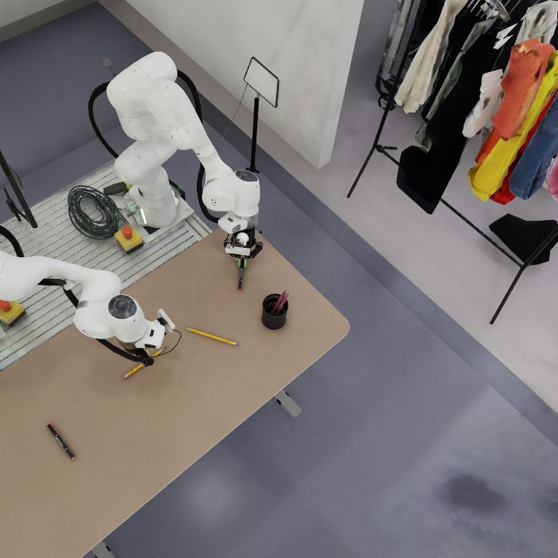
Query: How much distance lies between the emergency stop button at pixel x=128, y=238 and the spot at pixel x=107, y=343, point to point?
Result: approx. 63 cm
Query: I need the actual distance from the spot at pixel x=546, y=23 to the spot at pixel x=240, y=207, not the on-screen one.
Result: approx. 126 cm
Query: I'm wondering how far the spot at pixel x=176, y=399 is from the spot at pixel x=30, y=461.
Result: approx. 44 cm
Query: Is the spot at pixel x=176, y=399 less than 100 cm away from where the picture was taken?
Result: no
